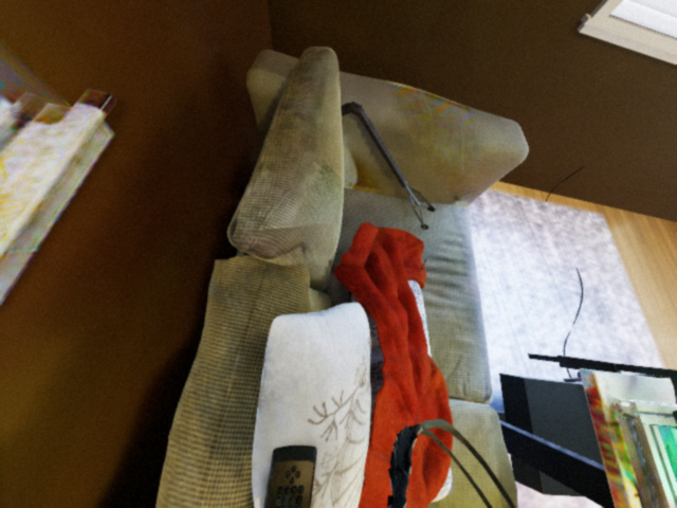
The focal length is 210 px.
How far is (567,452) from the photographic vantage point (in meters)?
0.673

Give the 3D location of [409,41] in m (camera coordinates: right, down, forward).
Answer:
(0.359, -1.066, 1.039)

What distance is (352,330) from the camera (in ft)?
1.170

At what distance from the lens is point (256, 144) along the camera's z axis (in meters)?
1.133

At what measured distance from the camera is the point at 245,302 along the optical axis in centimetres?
35.1

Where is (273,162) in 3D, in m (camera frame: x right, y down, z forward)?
(-0.119, -0.167, 0.378)

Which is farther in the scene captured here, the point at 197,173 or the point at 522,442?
the point at 522,442

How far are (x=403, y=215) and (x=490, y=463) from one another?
35.20 inches

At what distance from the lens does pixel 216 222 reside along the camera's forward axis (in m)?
0.841

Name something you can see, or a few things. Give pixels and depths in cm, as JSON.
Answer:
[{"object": "cushion", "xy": [308, 199], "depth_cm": 39.4}, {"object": "long thin dark pole", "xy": [352, 105], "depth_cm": 61.3}, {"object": "black remote", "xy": [293, 487], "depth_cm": 23.4}, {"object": "white pillow", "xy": [306, 370], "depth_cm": 26.2}]

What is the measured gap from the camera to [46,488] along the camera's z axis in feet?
1.254

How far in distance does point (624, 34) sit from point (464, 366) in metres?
1.583

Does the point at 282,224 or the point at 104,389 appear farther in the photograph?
the point at 104,389

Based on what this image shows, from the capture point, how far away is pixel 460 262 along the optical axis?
88.4 cm

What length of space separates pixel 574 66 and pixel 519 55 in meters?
0.294

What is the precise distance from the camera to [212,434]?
275mm

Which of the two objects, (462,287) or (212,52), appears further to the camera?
(462,287)

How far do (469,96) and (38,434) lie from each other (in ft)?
6.568
